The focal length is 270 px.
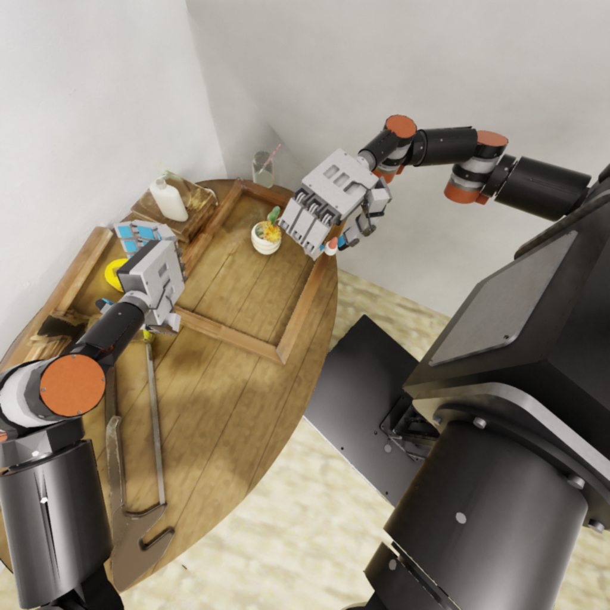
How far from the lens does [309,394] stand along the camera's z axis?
2.375 feet

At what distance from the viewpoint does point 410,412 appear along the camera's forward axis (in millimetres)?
1076

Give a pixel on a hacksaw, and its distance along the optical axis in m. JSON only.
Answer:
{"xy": [124, 532], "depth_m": 0.559}

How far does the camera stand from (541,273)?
0.363 metres

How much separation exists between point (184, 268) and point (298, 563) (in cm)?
139.6

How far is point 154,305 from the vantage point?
424 mm

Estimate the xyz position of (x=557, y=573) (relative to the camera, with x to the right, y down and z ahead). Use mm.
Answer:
(208, 221, 224)

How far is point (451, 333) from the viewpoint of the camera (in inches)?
18.74

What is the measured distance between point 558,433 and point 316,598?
1.483 m

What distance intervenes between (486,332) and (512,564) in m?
0.239

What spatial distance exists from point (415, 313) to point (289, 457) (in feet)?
3.642

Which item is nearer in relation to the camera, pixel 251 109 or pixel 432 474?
pixel 432 474

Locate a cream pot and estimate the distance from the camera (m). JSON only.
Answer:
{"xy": [267, 242], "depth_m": 0.785}

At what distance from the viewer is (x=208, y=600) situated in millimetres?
1119

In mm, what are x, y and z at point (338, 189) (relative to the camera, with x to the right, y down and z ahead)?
(60, -209, 493)

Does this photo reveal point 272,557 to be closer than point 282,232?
No

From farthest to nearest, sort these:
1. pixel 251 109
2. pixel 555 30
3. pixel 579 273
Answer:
1. pixel 251 109
2. pixel 555 30
3. pixel 579 273

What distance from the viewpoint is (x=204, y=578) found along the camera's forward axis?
1142 mm

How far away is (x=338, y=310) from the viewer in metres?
1.665
